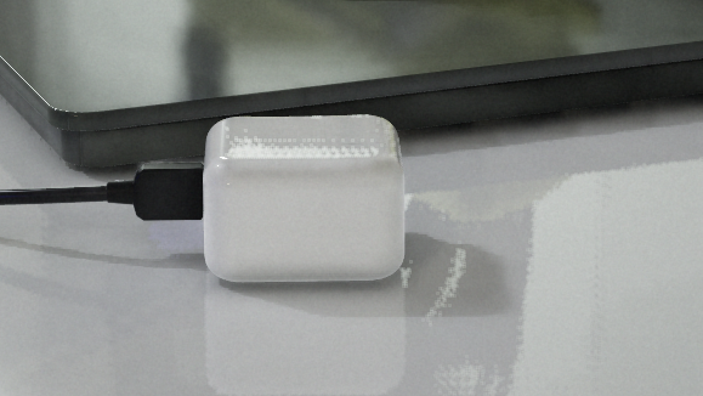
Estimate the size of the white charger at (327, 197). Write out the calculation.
Real size ≈ 4.5 cm
Edge pixels: (202, 200), (404, 196)
Size in the image = √((404 - 202)² + (200 - 196)²) = 202 px
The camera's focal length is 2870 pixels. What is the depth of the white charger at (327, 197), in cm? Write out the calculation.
Distance from the camera = focal length × real size / size in the image = 2870 × 4.5 / 202 = 63.9 cm
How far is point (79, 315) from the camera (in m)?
0.626
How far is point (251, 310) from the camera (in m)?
0.628
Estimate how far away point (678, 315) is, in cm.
62.1
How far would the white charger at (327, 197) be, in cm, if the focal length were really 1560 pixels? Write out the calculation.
Distance from the camera = focal length × real size / size in the image = 1560 × 4.5 / 202 = 34.8 cm
